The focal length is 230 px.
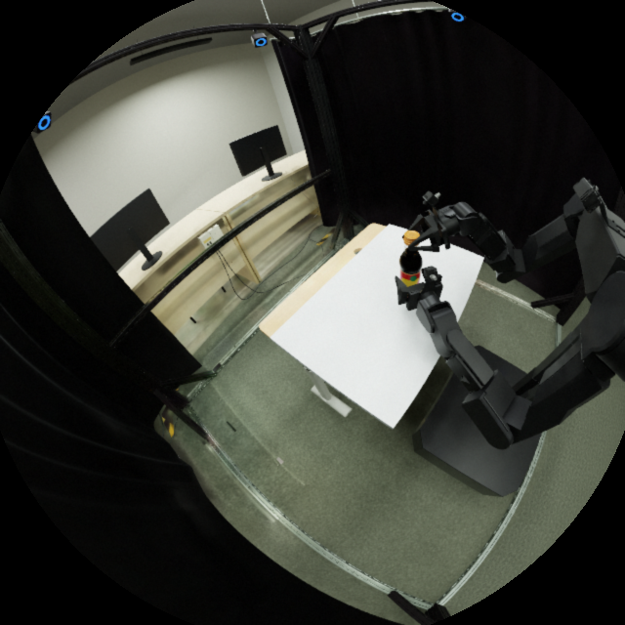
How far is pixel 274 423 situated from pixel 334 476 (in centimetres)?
46.1

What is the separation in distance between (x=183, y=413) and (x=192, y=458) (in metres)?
0.33

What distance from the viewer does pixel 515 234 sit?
3.774ft

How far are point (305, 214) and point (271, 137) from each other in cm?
83.3

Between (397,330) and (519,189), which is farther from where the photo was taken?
(519,189)

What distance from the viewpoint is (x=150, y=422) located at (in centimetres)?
129.7

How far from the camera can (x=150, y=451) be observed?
0.88 m

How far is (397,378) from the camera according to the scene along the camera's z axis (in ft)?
1.93

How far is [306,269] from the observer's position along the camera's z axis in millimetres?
2021

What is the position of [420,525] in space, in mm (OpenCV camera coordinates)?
(524, 1037, 684)

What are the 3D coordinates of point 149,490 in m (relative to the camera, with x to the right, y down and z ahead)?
(-0.697, 0.764, 0.595)

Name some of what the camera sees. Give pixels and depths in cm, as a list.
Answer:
- dark bottle (412, 268): 55.3 cm

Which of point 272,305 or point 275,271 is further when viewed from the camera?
point 275,271

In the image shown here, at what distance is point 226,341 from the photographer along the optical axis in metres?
1.71

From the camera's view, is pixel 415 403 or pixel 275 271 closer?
pixel 415 403

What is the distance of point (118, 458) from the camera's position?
57.1 centimetres

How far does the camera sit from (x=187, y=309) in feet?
5.21

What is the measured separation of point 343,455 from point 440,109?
2116 millimetres
